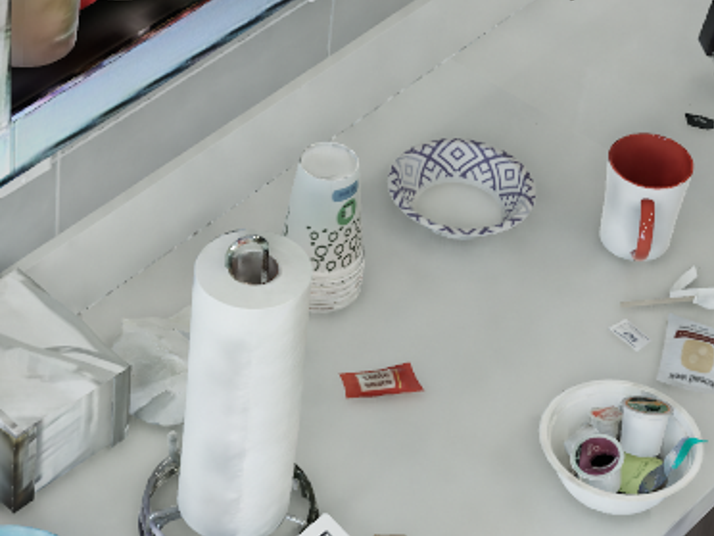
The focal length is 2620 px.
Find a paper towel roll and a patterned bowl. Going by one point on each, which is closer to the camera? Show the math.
Paper towel roll: at (225, 371), depth: about 219.7 cm
Patterned bowl: at (463, 196), depth: about 279.0 cm
Depths: 219.7 < 279.0
Answer: paper towel roll
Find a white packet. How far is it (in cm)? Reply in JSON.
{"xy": [686, 342], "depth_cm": 264.0}
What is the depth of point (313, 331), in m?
2.605
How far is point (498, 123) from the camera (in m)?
2.896
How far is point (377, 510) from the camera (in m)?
2.430
